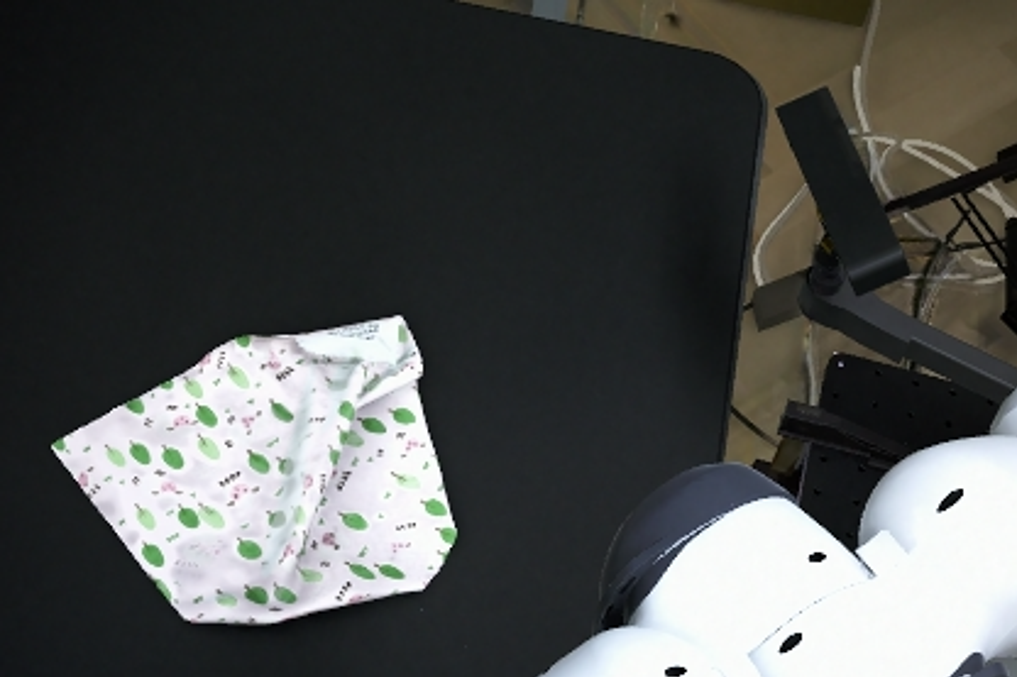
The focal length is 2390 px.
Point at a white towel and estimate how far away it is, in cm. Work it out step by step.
Position in the image: (218, 455)
Edges: (102, 515), (430, 440)
Size in the image = √((430 - 102)² + (515 - 440)²) = 336 px
Physical size ≈ 24.4 cm
Distance from the camera = focal length · physical size / size in the image = 2390 · 24.4 / 336 = 173.6 cm
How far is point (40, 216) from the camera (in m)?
1.84
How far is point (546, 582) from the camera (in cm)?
173.4
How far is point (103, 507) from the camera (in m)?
1.71
